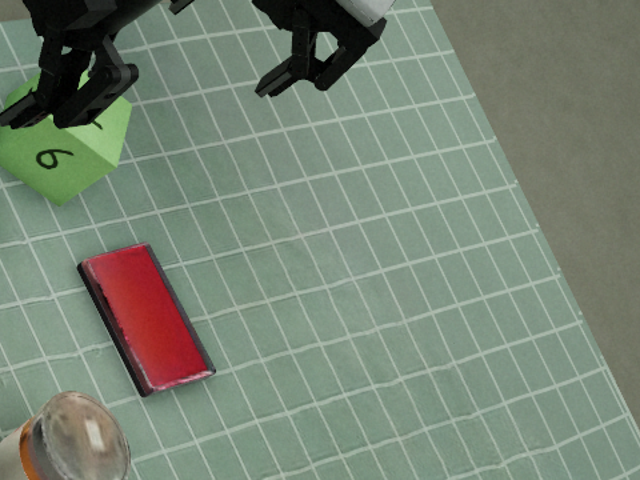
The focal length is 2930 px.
The red rectangular slab at [139, 387] — depth, in m? No need to be exact. Digits only. 2.3
The surface at [211, 30] — depth, in m? No need to be exact. Digits only. 2.5
The surface at [210, 11] — depth, in m? No need to be exact. Digits only. 2.6
The surface at [256, 446] — depth, in m? No need to be exact. Digits only. 2.3
The surface at [391, 108] — depth, in m? No need to be exact. Digits only. 2.7
The surface at [294, 362] — depth, in m? No need to be exact. Digits only. 2.4
Ranking the surface at [27, 228] and the surface at [130, 11] by distance from the camera, which comes out farther? surface at [27, 228]
How far do you reckon the red rectangular slab at [139, 387] is from the surface at [210, 11], in m? No need to be exact. Digits only. 0.4
